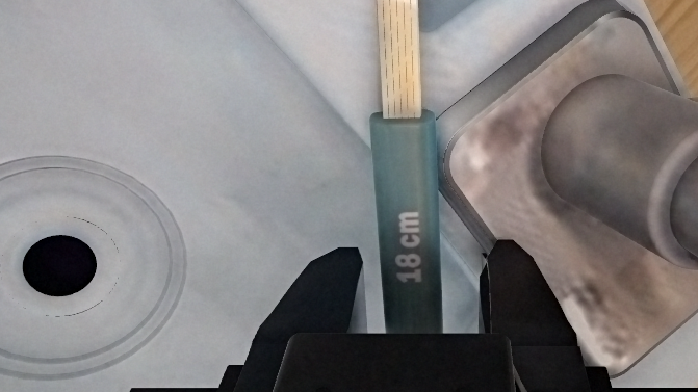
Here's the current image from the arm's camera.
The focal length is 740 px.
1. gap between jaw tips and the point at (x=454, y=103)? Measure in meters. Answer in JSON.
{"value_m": 0.044}
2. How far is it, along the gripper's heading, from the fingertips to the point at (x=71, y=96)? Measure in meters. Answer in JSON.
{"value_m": 0.040}
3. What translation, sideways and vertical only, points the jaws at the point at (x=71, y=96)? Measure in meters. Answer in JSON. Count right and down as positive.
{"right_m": -0.090, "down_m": -0.033}
